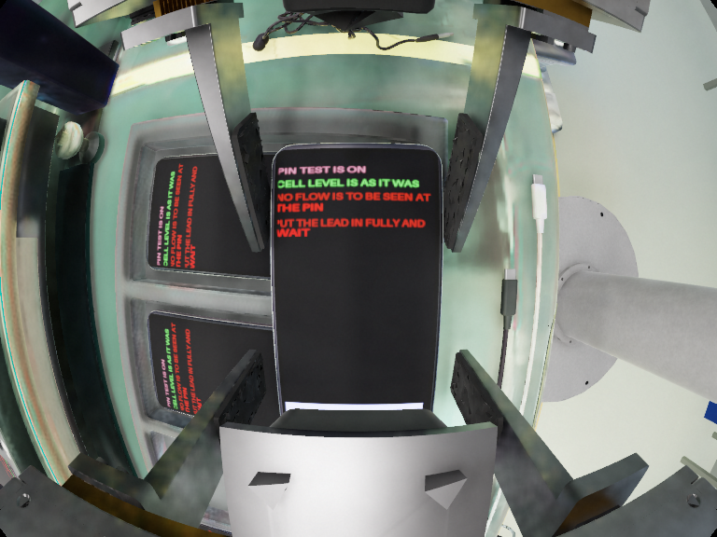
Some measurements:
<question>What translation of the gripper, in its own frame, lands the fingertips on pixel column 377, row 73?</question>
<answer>Using the gripper's own axes, the move from the fingertips to pixel column 377, row 73 is 12 mm to the right, 166 mm up and 68 mm forward.</answer>
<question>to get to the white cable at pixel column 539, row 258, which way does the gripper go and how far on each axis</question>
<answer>Estimate: 117 mm to the right, 47 mm up and 49 mm forward.</answer>
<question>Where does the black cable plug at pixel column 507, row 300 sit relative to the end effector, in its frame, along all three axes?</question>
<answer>Should be 92 mm to the right, 22 mm up and 43 mm forward.</answer>
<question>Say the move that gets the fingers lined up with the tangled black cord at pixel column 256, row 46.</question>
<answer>The move is 69 mm to the left and 191 mm up.</answer>
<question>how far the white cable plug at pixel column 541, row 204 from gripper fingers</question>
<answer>152 mm away.</answer>
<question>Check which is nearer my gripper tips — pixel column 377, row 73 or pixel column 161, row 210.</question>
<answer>It's pixel column 161, row 210 that's closer.</answer>
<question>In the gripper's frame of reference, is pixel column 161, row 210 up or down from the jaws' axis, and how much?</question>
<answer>In the gripper frame, the vertical correction needed to align with pixel column 161, row 210 is 80 mm up.</answer>
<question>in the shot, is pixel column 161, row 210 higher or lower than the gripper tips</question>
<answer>In the shot, pixel column 161, row 210 appears higher than the gripper tips.</answer>
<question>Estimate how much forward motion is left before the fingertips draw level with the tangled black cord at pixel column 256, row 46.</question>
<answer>62 mm ahead.</answer>
